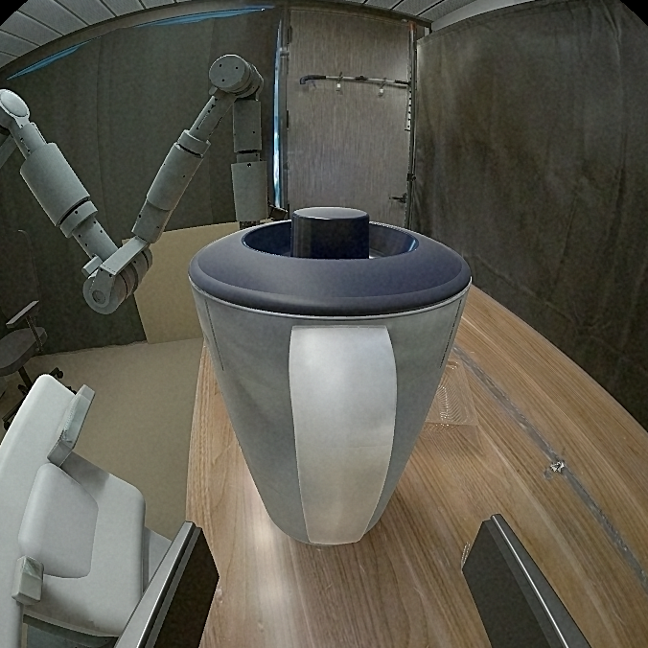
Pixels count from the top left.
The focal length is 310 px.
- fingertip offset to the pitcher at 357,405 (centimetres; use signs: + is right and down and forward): (+0.3, -4.8, +2.1)
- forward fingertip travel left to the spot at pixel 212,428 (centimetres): 29.1
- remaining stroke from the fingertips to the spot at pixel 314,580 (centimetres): 10.9
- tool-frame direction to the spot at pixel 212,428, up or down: down
